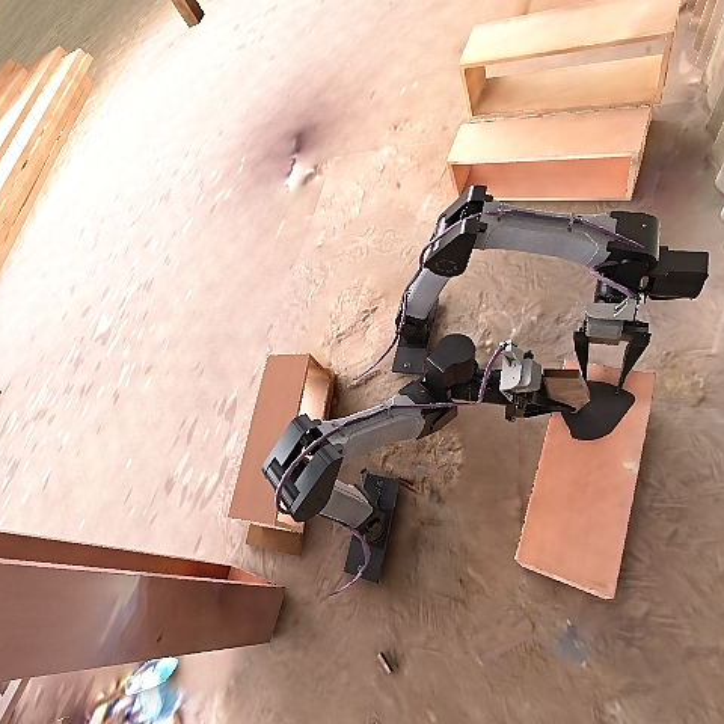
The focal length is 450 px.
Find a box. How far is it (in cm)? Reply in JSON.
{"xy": [576, 153], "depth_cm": 96.8}
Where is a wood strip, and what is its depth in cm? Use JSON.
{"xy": [567, 388], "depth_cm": 66.1}
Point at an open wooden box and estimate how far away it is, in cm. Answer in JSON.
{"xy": [646, 21], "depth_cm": 85.0}
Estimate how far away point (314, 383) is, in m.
1.143
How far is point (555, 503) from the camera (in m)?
0.704
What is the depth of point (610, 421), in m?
0.716
